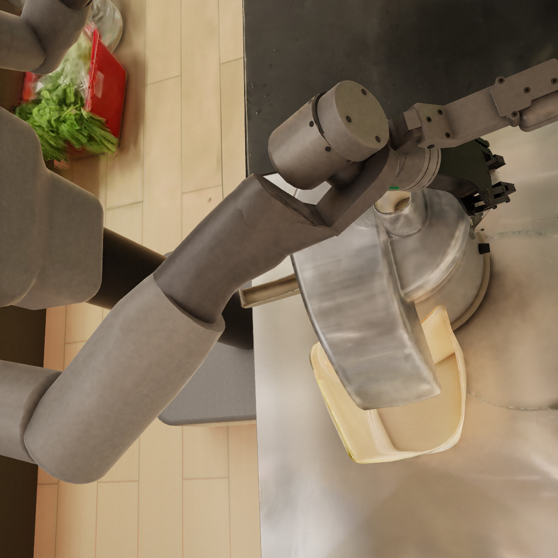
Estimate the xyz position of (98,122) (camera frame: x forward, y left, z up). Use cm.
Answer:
(208.5, 58.9, 51.1)

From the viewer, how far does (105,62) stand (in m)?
2.229

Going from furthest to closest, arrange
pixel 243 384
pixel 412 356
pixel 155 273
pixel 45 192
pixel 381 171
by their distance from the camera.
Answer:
1. pixel 243 384
2. pixel 45 192
3. pixel 412 356
4. pixel 155 273
5. pixel 381 171

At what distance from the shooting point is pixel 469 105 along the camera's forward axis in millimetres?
507

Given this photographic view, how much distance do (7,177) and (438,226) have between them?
1.699 ft

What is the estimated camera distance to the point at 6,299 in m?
0.787

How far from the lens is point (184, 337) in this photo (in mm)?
499

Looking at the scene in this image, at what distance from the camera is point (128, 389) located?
0.503m

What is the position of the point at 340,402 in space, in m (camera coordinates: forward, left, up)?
(0.776, -0.074, -0.150)

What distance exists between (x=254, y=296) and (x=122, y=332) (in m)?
0.380

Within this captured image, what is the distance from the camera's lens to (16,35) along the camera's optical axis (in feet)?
3.143

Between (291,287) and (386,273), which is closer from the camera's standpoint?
(386,273)

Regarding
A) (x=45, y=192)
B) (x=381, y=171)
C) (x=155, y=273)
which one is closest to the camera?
(x=381, y=171)

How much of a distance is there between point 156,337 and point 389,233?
11.69 inches

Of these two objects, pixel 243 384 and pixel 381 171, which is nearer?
pixel 381 171

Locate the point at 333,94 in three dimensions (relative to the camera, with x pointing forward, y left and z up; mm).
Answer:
(459, -39, 132)

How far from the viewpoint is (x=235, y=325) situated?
144.6 centimetres

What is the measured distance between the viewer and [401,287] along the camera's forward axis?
66.2cm

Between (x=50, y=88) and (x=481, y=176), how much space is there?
1.854m

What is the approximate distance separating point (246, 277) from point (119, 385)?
13.1cm

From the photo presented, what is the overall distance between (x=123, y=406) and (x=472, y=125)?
0.355m

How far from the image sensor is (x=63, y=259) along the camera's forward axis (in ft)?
2.920

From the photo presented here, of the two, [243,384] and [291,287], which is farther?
[243,384]
